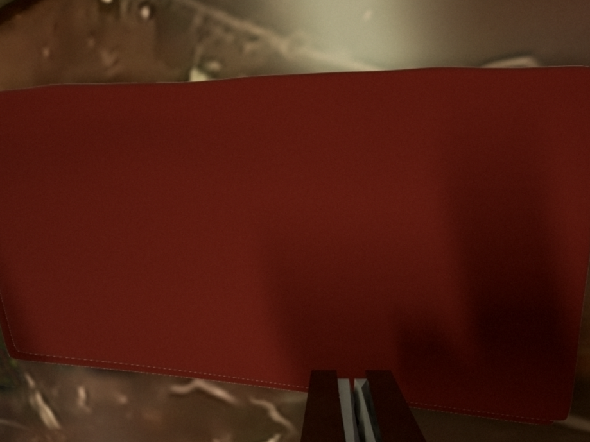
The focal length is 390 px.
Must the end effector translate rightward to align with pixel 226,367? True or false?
False.
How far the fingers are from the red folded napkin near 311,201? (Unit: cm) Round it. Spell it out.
Eight centimetres.
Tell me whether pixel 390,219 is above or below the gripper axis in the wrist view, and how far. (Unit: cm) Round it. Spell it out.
Up by two centimetres.
